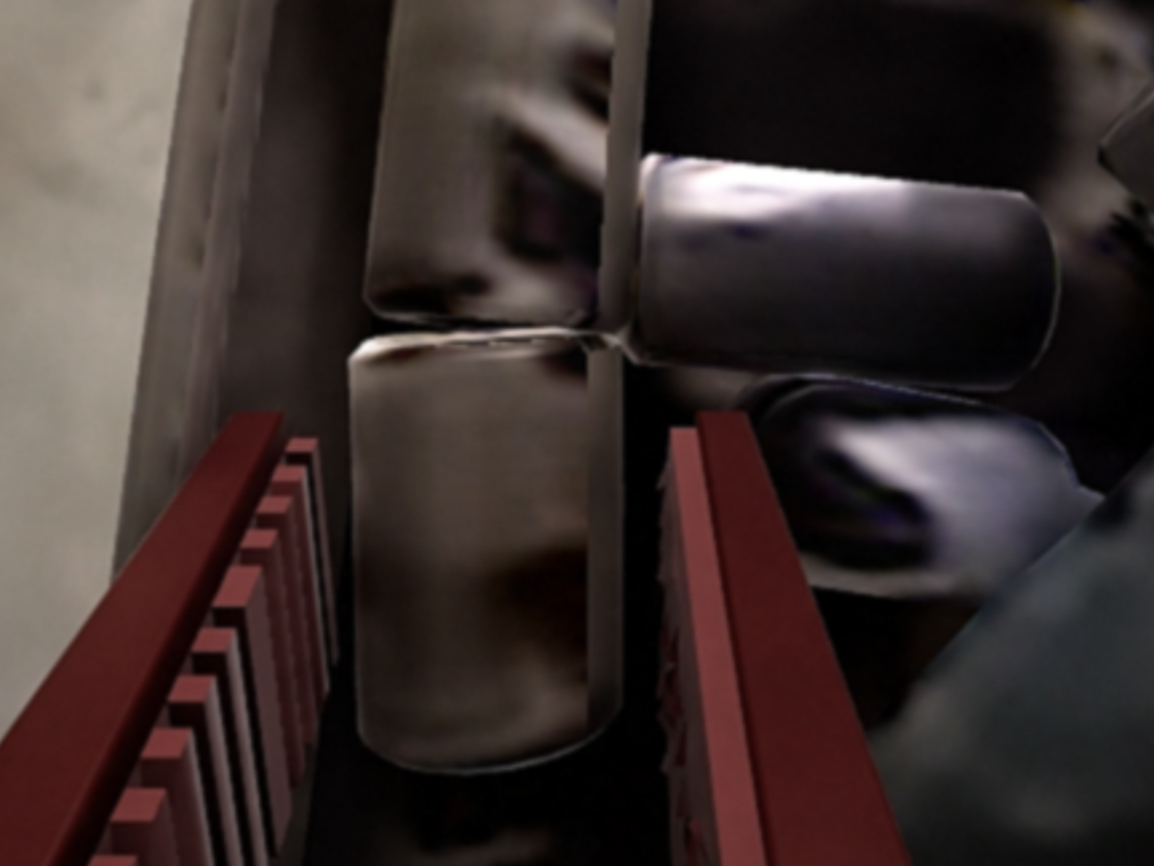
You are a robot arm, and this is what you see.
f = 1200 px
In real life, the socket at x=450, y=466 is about 3.3 cm long.
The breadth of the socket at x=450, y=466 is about 2.1 cm.
